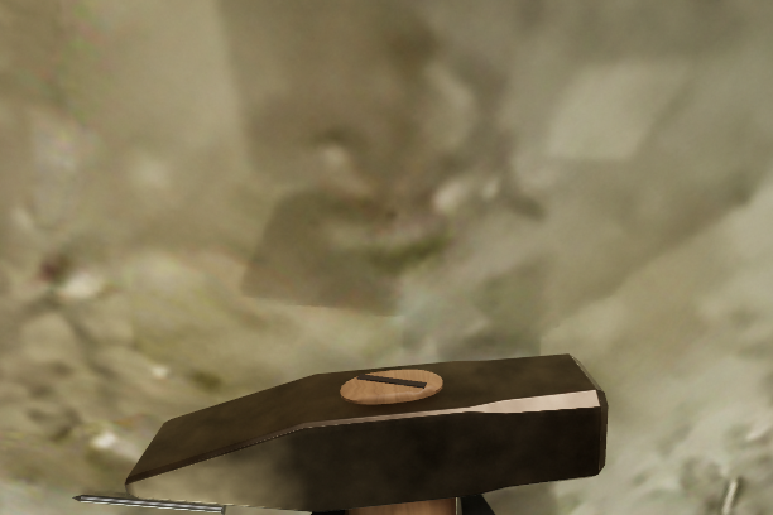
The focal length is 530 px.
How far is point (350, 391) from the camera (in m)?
0.120
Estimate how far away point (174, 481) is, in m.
0.114
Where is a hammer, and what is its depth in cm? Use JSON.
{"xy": [441, 448], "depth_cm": 11.6}
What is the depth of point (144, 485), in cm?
11.3
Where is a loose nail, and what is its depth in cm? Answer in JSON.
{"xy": [217, 508], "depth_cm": 18.0}
